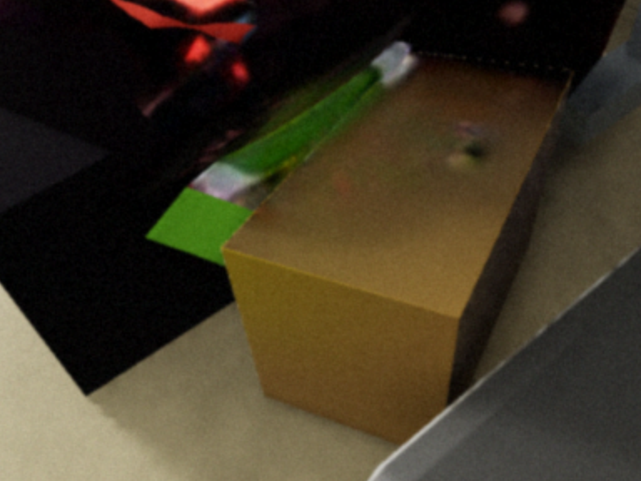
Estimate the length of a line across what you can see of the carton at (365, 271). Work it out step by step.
True size ≈ 46.9 cm
Edge pixels: (313, 414), (445, 55)
Size in the image = sqrt((445 - 313)^2 + (414 - 55)^2) = 382 px
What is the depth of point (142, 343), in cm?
97.7
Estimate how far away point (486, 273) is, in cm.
68.2
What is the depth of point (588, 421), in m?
0.626
